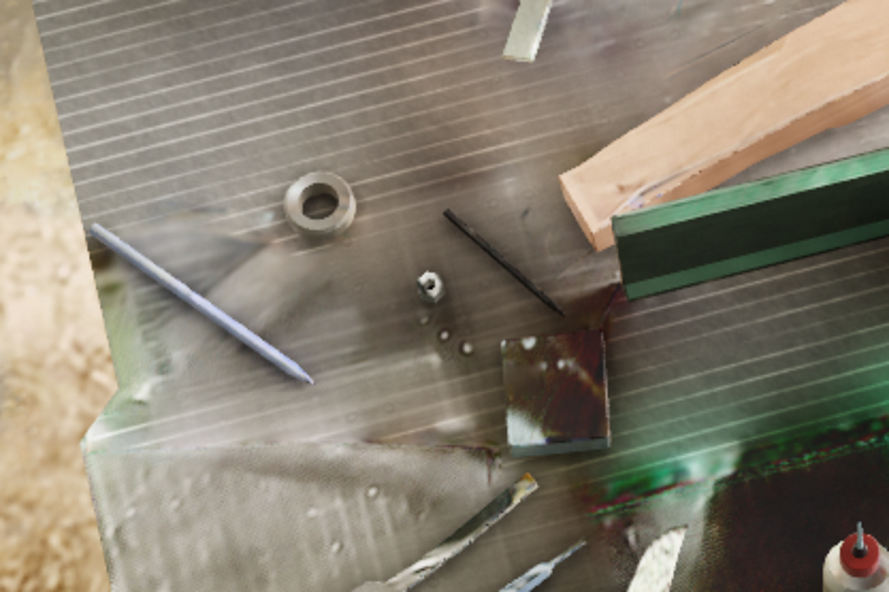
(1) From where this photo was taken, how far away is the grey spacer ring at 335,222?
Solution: 7.4 feet
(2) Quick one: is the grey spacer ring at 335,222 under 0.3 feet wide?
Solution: yes
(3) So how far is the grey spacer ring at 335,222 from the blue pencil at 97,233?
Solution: 0.5 feet
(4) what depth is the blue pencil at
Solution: 7.5 feet
